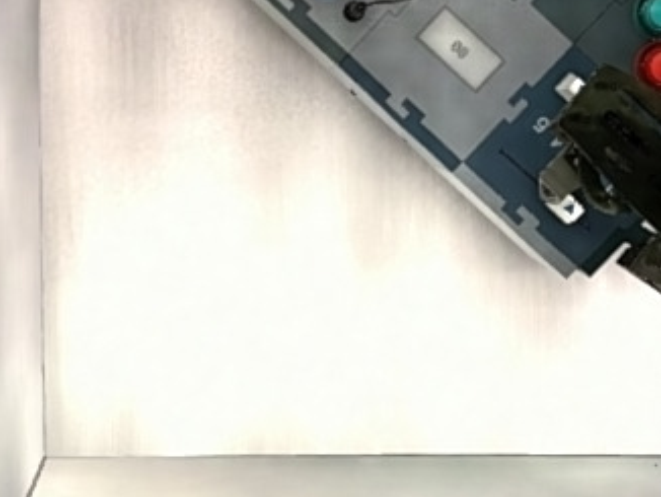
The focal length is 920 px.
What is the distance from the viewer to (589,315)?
2.352 ft

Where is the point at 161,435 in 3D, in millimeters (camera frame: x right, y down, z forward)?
(-129, 140, 701)

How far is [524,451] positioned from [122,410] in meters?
0.302

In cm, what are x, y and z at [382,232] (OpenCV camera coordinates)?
(3.7, -1.3, 69.1)

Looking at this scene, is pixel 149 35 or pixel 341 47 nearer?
pixel 341 47

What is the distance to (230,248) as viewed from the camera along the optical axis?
26.83 inches

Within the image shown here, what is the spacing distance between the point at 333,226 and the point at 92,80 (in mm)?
208

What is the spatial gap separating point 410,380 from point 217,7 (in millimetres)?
312

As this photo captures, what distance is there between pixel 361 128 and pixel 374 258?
0.097m

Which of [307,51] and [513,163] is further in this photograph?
[307,51]

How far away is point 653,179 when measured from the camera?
1.582 ft

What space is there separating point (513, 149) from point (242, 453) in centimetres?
30.5

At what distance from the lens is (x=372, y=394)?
711 millimetres

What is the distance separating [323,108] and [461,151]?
122 millimetres

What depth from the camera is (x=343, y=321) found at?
0.700 meters

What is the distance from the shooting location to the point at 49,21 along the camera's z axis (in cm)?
63.9

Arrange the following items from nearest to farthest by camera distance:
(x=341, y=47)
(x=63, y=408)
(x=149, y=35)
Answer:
(x=341, y=47)
(x=149, y=35)
(x=63, y=408)

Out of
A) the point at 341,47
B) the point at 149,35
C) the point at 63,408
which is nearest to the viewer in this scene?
the point at 341,47

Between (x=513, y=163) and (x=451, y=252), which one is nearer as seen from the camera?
(x=513, y=163)

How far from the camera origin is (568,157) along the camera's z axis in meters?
0.518

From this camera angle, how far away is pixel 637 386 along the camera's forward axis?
0.730m

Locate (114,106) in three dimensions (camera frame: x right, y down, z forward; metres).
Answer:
(-0.159, -0.104, 0.654)

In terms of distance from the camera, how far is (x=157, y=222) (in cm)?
67.3
